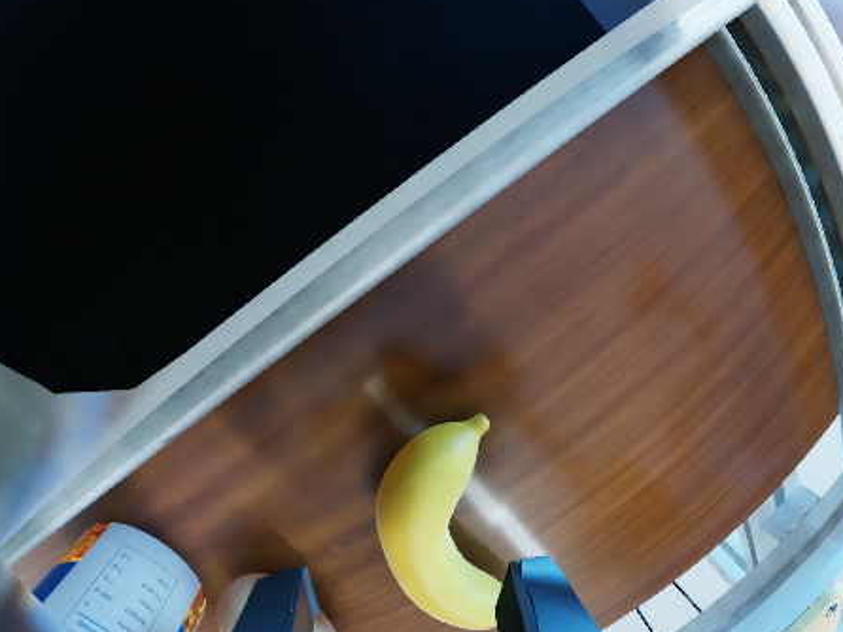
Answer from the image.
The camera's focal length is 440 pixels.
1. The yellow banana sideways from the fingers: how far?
Right by 0.8 centimetres
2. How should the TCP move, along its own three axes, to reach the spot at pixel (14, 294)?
Left by 9.7 centimetres; up by 7.8 centimetres; forward by 1.4 centimetres
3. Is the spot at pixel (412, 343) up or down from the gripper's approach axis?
Up
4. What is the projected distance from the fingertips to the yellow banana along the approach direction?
1.3 centimetres
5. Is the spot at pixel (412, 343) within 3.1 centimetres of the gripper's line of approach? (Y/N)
N
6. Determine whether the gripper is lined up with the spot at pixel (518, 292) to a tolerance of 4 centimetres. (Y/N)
N
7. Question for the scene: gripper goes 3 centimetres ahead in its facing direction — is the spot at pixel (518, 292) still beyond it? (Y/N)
Y
